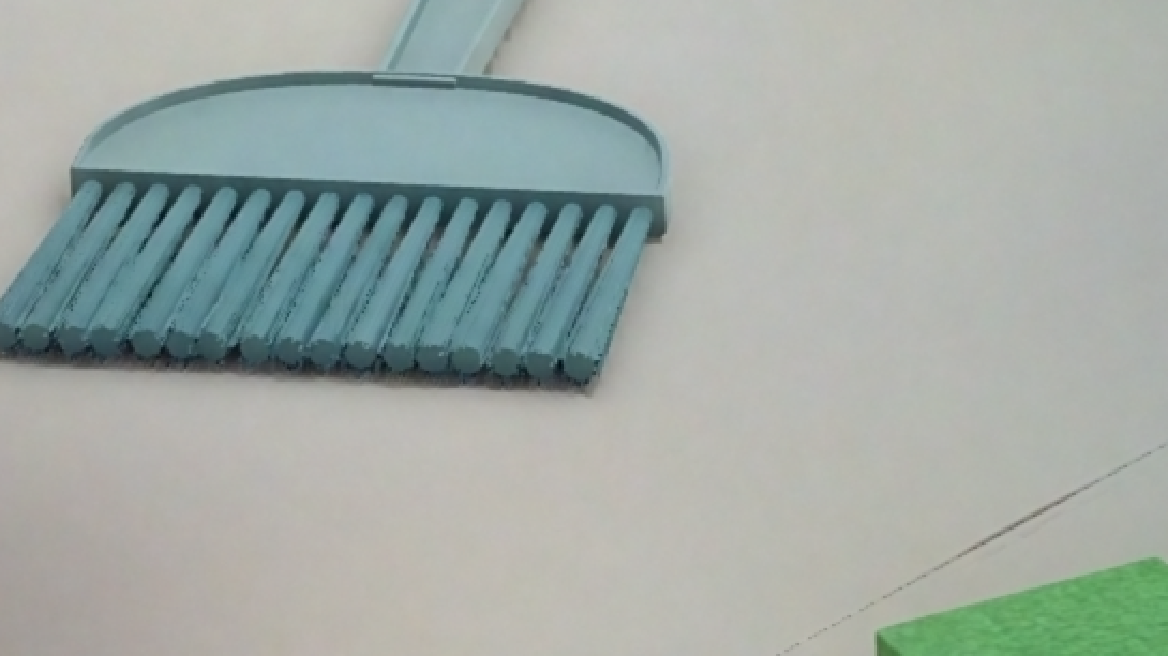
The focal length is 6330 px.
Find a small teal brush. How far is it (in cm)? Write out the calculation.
Position in the image: (551, 142)
Edges: (90, 133), (670, 159)
Size in pixels = sqrt((670 - 90)**2 + (159 - 133)**2) = 581 px
Actual size ~ 11.6 cm
Distance = focal length * actual size / size in pixels = 6330 * 11.6 / 581 = 126.4 cm
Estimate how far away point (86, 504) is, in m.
1.127
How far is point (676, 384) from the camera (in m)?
1.158
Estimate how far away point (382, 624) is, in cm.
108.0
